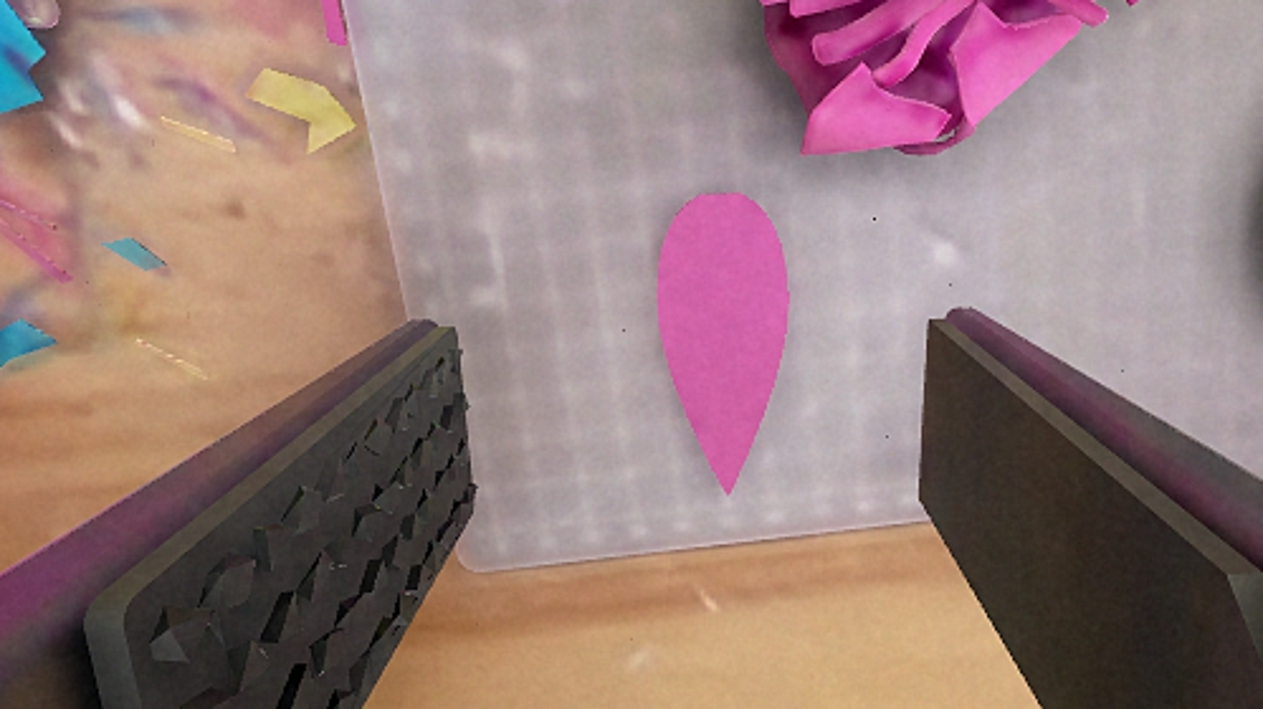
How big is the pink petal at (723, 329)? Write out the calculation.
Physical span: about 6.4 cm
Edges: (723, 192), (723, 490)
Apparent span = 490 - 192 = 298 px
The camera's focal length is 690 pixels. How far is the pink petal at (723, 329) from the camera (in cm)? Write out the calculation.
Distance = focal length * physical span / apparent span = 690 * 6.4 / 298 = 14.8 cm
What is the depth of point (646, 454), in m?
0.148
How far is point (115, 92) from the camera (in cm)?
13.1
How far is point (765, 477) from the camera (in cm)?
15.0
